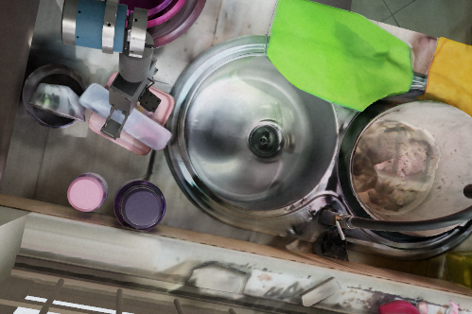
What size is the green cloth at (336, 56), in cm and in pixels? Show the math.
Physical span: about 36.9 cm
Edges: (266, 36), (413, 78)
Span in the image = sqrt((413 - 266)^2 + (78 - 36)^2) = 153 px
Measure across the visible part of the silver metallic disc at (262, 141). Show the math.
Physical span: about 38.8 cm
Edges: (194, 91), (320, 184)
Span in the image = sqrt((320 - 194)^2 + (184 - 91)^2) = 157 px
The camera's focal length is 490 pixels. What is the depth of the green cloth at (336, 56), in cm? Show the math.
Distance = focal length * physical span / span in the image = 490 * 36.9 / 153 = 118.2 cm
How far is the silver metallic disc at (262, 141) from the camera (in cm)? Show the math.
Distance = focal length * physical span / span in the image = 490 * 38.8 / 157 = 121.1 cm
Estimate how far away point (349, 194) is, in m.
1.327
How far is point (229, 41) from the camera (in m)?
1.120
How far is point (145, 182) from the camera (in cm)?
91.7
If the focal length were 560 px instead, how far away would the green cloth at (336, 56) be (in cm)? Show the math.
Distance = focal length * physical span / span in the image = 560 * 36.9 / 153 = 135.1 cm
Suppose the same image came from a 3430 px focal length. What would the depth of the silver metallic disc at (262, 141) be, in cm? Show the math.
Distance = focal length * physical span / span in the image = 3430 * 38.8 / 157 = 847.7 cm
